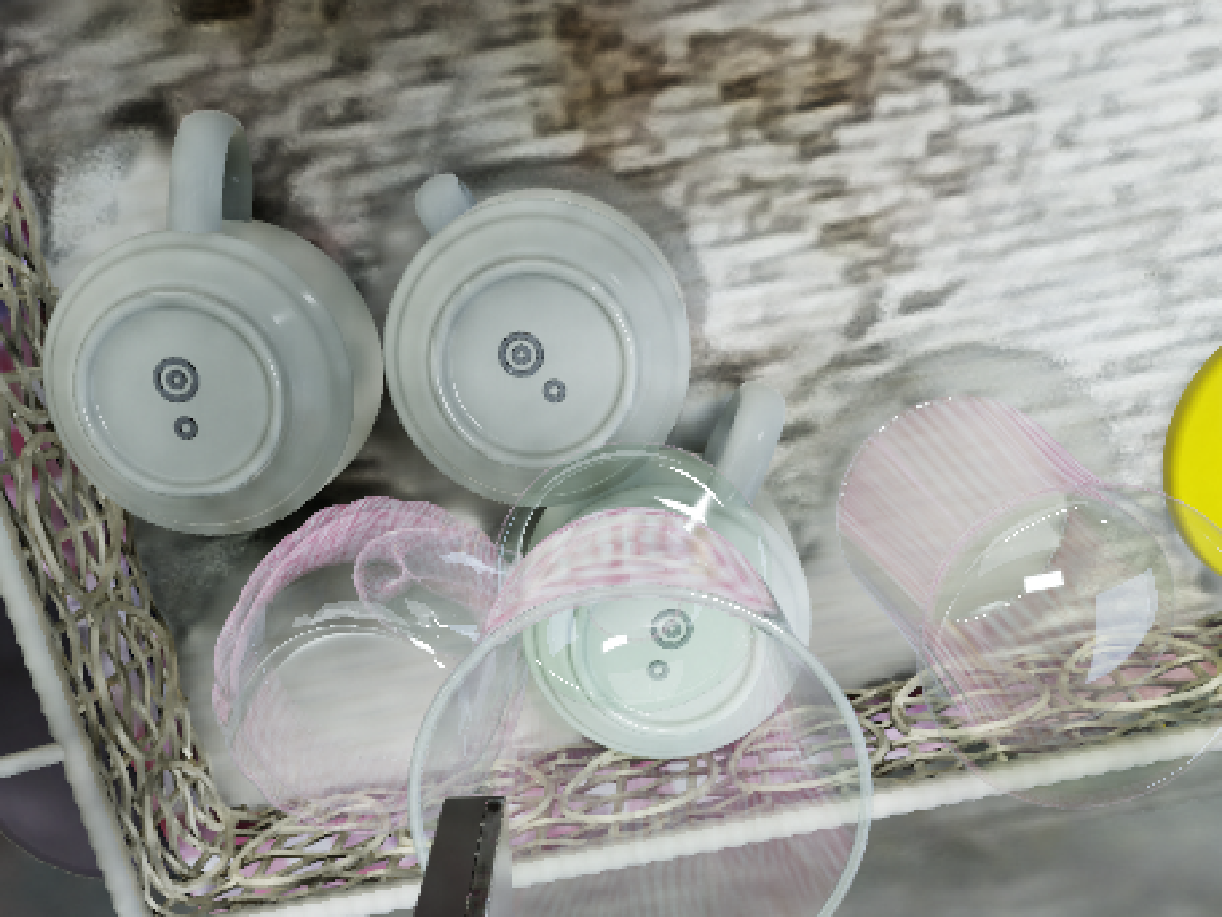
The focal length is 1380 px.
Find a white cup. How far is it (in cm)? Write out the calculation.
Pixel: (513, 379)
Opposite edges: (386, 325), (691, 369)
Apparent span = √((691 − 386)² + (369 − 325)²) = 308 px
Physical span ≈ 7.7 cm
Distance = focal length × physical span ÷ apparent span = 1380 × 7.7 ÷ 308 = 34.5 cm
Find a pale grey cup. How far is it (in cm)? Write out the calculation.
Pixel: (237, 384)
Opposite edges: (61, 441), (324, 254)
Apparent span = √((324 − 61)² + (441 − 254)²) = 323 px
Physical span ≈ 8.4 cm
Distance = focal length × physical span ÷ apparent span = 1380 × 8.4 ÷ 323 = 35.9 cm
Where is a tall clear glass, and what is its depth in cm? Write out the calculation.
Pixel: (992, 596)
Opposite edges: (951, 752), (1103, 483)
Apparent span = √((1103 − 951)² + (752 − 483)²) = 309 px
Physical span ≈ 6.4 cm
Distance = focal length × physical span ÷ apparent span = 1380 × 6.4 ÷ 309 = 28.6 cm
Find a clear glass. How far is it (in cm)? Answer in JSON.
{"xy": [698, 762], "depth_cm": 30.1}
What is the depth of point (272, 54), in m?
0.364
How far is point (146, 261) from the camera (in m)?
0.333
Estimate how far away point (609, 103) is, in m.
0.369
